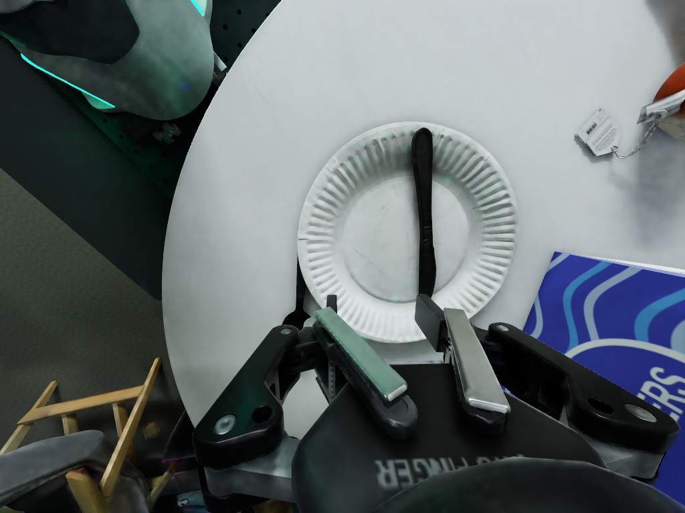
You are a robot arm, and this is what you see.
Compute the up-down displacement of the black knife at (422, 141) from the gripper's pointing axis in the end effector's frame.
0.128 meters up
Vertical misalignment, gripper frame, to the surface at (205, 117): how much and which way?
0.151 meters up
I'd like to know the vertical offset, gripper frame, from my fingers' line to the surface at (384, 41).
0.215 meters up
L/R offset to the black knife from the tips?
0.052 meters to the right
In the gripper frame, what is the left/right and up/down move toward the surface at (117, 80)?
0.234 meters to the left and 0.186 meters up
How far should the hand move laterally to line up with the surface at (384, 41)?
0.017 meters to the right
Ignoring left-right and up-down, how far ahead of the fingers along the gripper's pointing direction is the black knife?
about 0.071 meters
